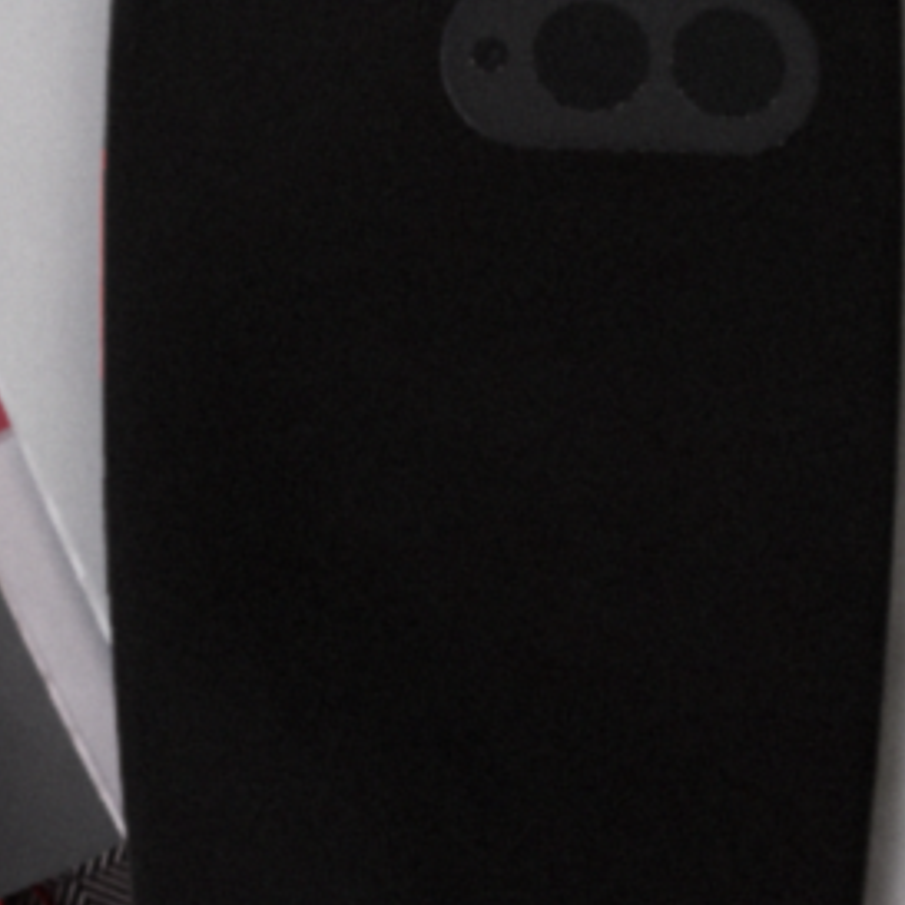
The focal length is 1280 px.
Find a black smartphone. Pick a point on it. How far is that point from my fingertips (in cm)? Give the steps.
Where the fingertips would meet: at (502, 531), depth ≈ 8.7 cm
Black smartphone: at (372, 346), depth ≈ 11.7 cm
Forward = object depth − fingertip depth = 11.7 − 8.7 = 3.0 cm
Right of the fingertips ≈ -1.3 cm
Down from the fingertips ≈ -2.0 cm
Total distance = √(forward² + right² + down²) = √(3.0² + (-1.3)² + (-2.0)²) = 3.8 cm
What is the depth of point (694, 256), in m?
0.116
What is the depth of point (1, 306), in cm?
12.6
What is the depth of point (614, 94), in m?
0.112
